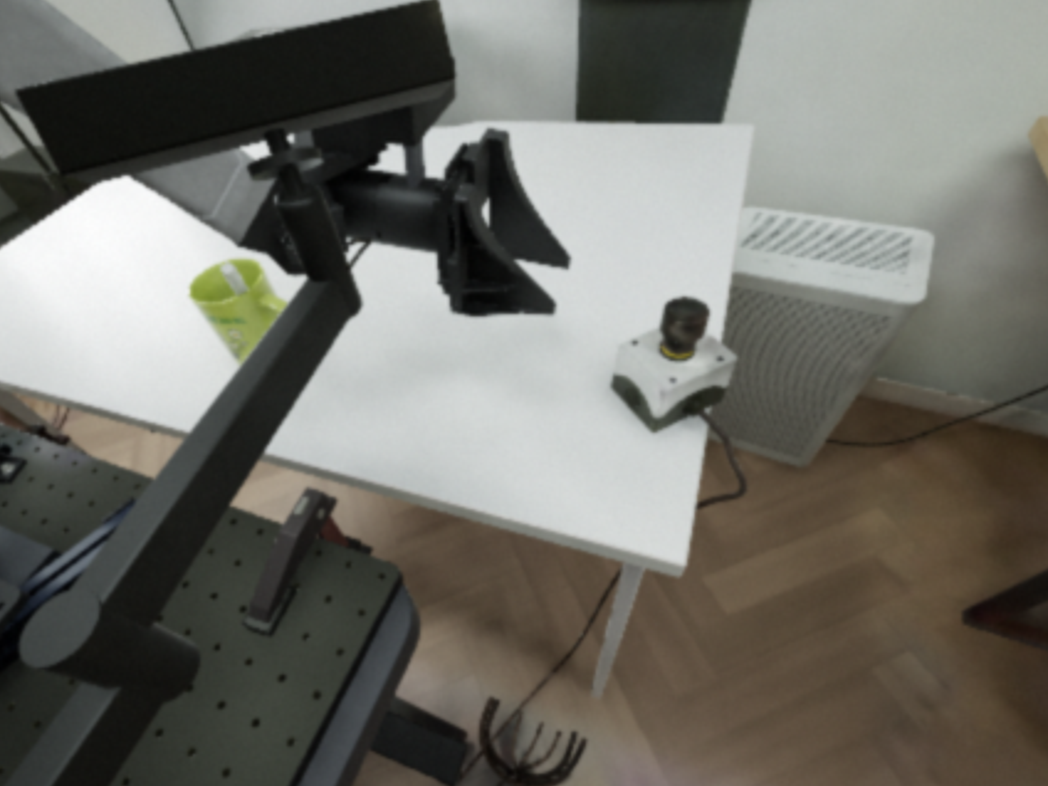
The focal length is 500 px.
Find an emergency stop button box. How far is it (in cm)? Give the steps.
Position in the image: (663, 359)
Edge pixels: (647, 334), (709, 405)
Apparent size = √((709 − 647)² + (405 − 334)²) = 94 px
Real size ≈ 9.0 cm
Distance = focal length × real size ÷ apparent size = 500 × 9.0 ÷ 94 = 47.9 cm
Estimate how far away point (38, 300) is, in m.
0.773
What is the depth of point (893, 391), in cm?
130.7
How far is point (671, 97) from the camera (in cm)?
105.2
